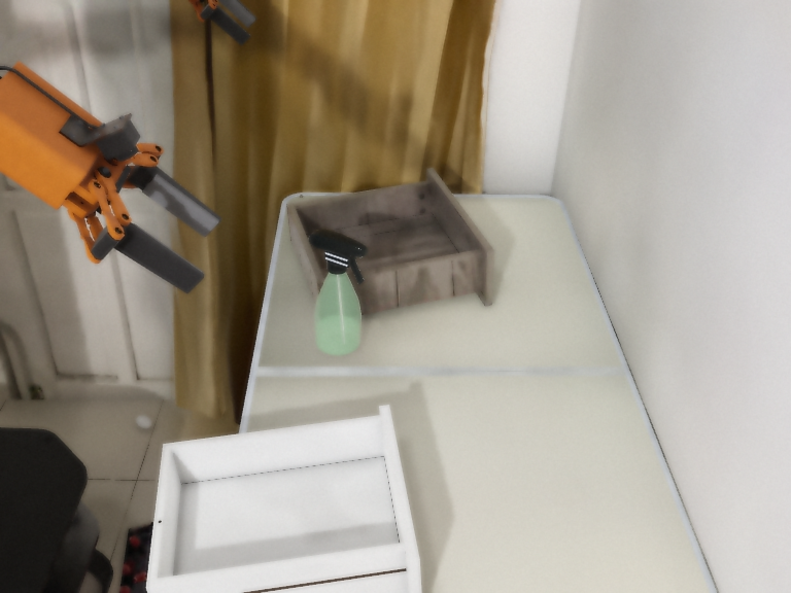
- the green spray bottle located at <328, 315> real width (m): 0.07
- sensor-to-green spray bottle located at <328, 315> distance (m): 1.35
